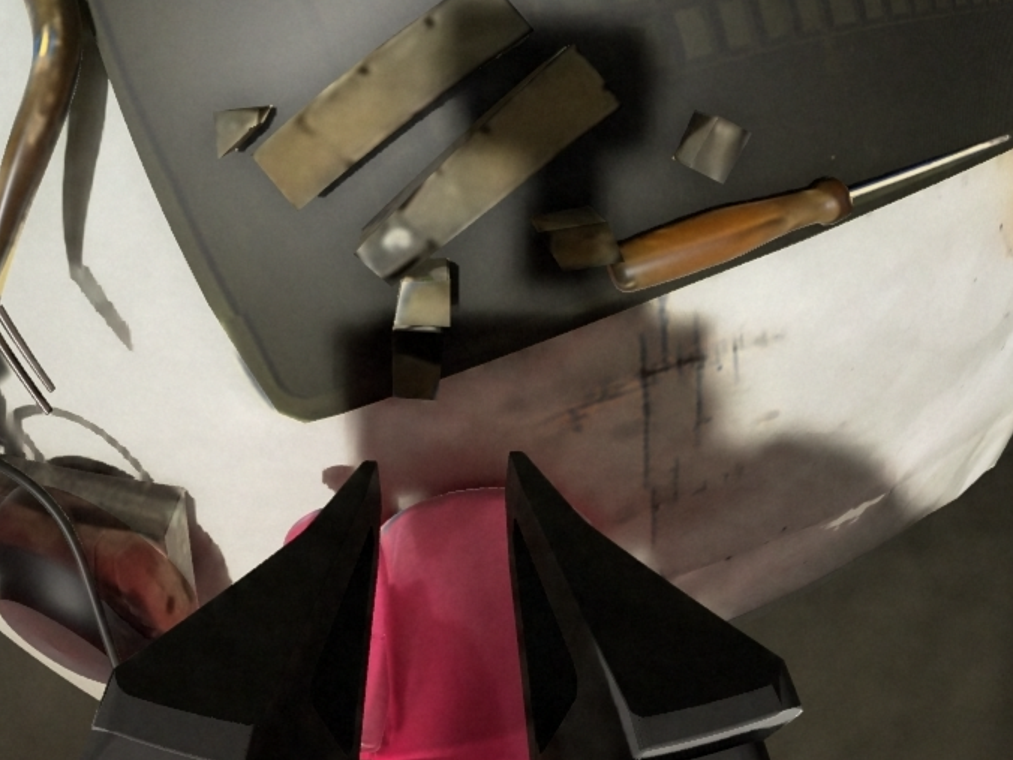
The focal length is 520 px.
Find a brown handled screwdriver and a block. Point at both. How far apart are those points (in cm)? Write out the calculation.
Brown handled screwdriver: at (678, 240), depth: about 12.5 cm
Block: at (426, 359), depth: about 14.0 cm
Gap in the image plane: about 7.3 cm
Depth gap = 14.0 - 12.5 = 1.5 cm
Straight-line distance = sqrt(gap in the image plane^2 + depth gap^2) = sqrt(7.3^2 + 1.5^2) = 7.5 cm
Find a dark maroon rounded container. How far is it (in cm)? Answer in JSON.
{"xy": [86, 537], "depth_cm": 14.1}
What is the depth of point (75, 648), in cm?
13.0
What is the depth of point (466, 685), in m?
0.117
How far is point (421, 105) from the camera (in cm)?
10.5
